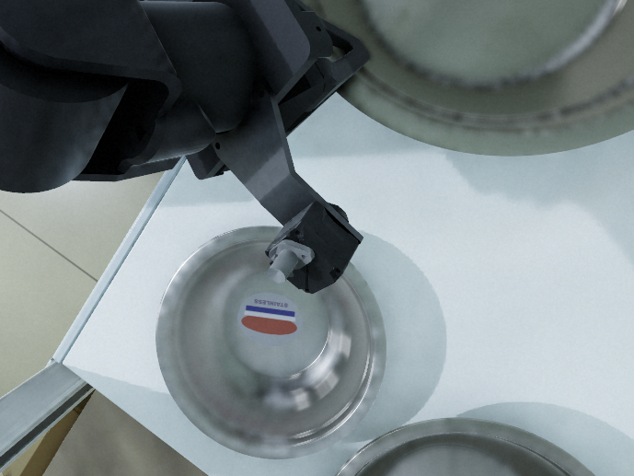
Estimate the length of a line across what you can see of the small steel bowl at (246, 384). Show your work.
Actual size ≈ 17.0 cm
Edges: (164, 291), (375, 399)
Apparent size = √((375 - 164)² + (399 - 291)²) = 237 px
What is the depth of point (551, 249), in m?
0.395
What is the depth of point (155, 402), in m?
0.451
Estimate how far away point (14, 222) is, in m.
0.962
